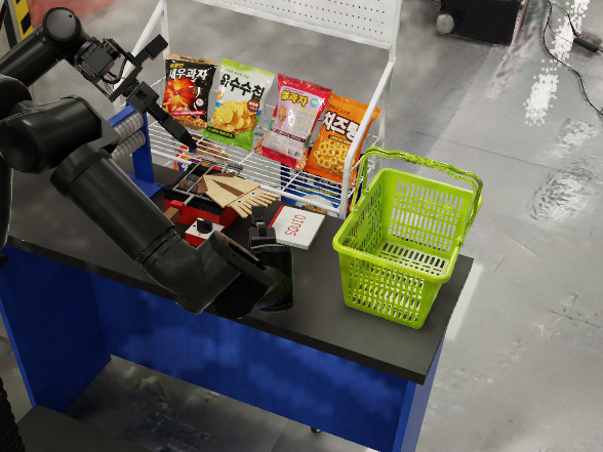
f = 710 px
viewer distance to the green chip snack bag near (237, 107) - 6.6 feet
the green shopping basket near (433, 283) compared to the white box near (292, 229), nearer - the green shopping basket
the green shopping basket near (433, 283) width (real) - 0.8 feet
